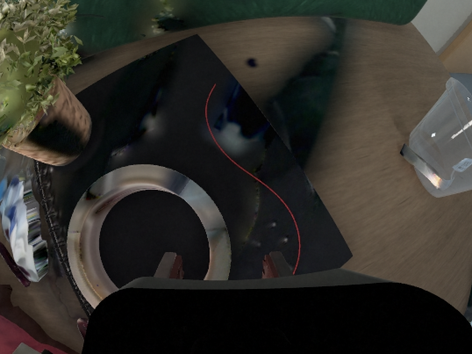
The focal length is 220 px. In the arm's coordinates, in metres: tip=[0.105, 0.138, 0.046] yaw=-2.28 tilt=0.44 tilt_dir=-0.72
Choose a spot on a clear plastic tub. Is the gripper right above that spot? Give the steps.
Clear plastic tub: at (455, 132)
Spot straight below the gripper: (222, 265)
Offset right in the image ~ 0.186 m
Offset up in the image ~ 0.069 m
Image right, in the arm's axes = (cos(yaw), sin(yaw)) = (cos(-2.28), sin(-2.28)) = (-0.651, -0.759)
Image up, in the arm's axes = (-sin(yaw), cos(yaw)) = (0.759, -0.651)
Move = offset right * image right + offset up * image up = 0.186 * (-0.651, -0.759) + 0.069 * (0.759, -0.651) = (-0.069, -0.186) m
New position = tip + move = (0.105, 0.138) + (-0.069, -0.186) = (0.036, -0.048) m
Length of the move = sqrt((-0.069)**2 + (-0.186)**2) = 0.198 m
Lined up (within 0.02 m)? 0.198 >= 0.02, so no
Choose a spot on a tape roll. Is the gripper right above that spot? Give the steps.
Tape roll: at (103, 189)
Spot straight below the gripper: (222, 265)
Offset right in the image ~ -0.069 m
Offset up in the image ~ 0.039 m
Image right, in the arm's axes = (cos(yaw), sin(yaw)) = (cos(-2.28), sin(-2.28)) = (-0.651, -0.759)
Image up, in the arm's axes = (-sin(yaw), cos(yaw)) = (0.759, -0.651)
Move = offset right * image right + offset up * image up = -0.069 * (-0.651, -0.759) + 0.039 * (0.759, -0.651) = (0.075, 0.027) m
New position = tip + move = (0.105, 0.138) + (0.075, 0.027) = (0.180, 0.165) m
Length of the move = sqrt(0.075**2 + 0.027**2) = 0.080 m
Lined up (within 0.02 m)? 0.080 >= 0.02, so no
